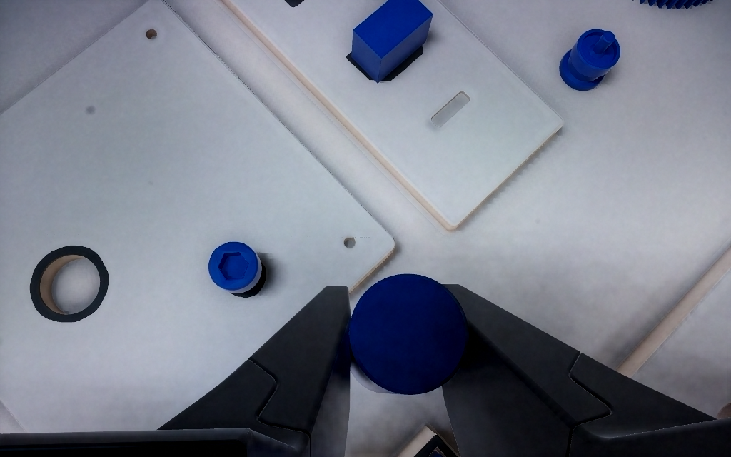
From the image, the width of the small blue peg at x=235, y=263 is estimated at 0.014 m.
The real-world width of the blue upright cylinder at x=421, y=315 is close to 0.016 m.
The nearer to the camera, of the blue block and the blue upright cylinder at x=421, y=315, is the blue upright cylinder.
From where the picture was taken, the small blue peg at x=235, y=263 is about 0.160 m away.
